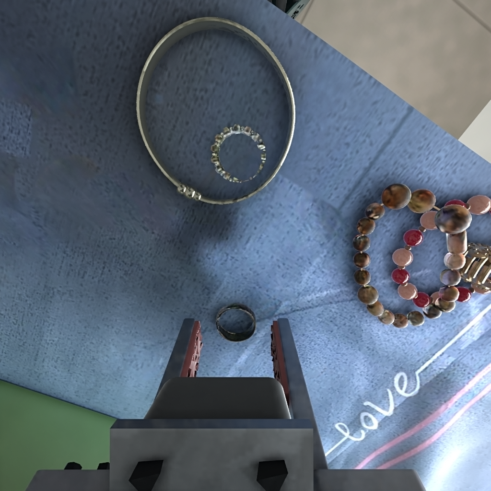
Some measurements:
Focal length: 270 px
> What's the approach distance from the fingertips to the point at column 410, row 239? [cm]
0.5 cm along the approach axis.
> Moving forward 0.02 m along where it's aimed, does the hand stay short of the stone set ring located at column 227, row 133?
No.
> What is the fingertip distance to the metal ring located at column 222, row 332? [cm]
The fingertips are 1.3 cm from the metal ring located at column 222, row 332.
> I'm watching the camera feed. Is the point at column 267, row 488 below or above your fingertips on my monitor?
In the shot, the point at column 267, row 488 is below the fingertips.
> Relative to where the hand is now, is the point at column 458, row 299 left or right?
The point at column 458, row 299? right.
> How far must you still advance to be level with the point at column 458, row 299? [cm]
That'd be 0.5 cm.
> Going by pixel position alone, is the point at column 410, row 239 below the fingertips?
No.
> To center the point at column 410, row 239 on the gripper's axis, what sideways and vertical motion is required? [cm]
Aligning the claw with the point at column 410, row 239 in the gripper's frame takes 7.7 cm right and 4.8 cm up.
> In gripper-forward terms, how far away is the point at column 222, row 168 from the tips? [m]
The point at column 222, row 168 is 0.008 m ahead.
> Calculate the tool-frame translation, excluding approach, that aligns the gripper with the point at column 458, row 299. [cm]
To line the gripper up with the point at column 458, row 299 in its own frame, it should move 10.9 cm right and 1.6 cm up.
